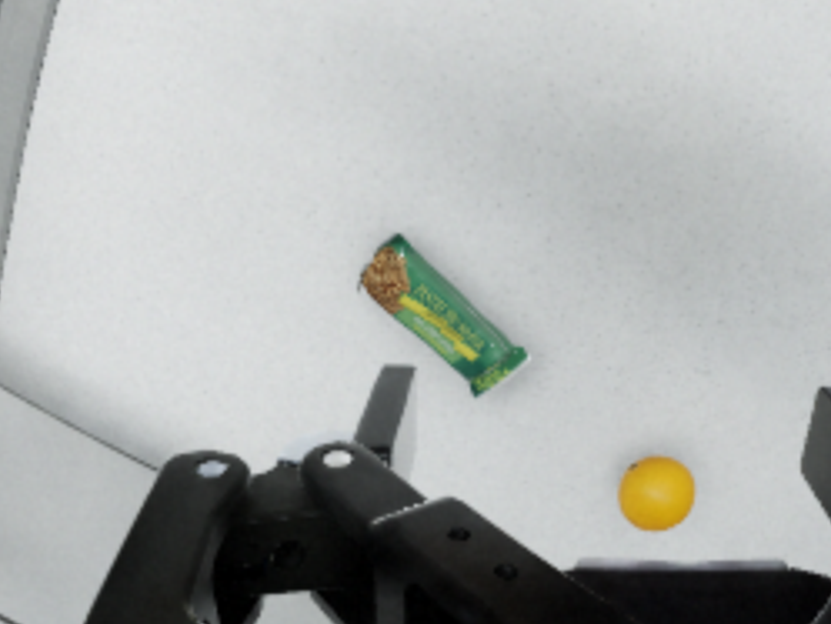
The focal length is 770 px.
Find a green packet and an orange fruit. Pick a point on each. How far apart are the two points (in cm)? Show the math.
Green packet: pixel (405, 298), depth ≈ 49.7 cm
Orange fruit: pixel (669, 488), depth ≈ 53.5 cm
Gap in the image plane ≈ 23.1 cm
Depth gap = 53.5 - 49.7 = 3.8 cm
Straight-line distance = √(gap in the image plane² + depth gap²) = √(23.1² + 3.8²) = 23.4 cm
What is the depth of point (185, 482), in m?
0.103
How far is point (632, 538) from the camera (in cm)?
62.9
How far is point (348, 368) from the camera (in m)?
0.563
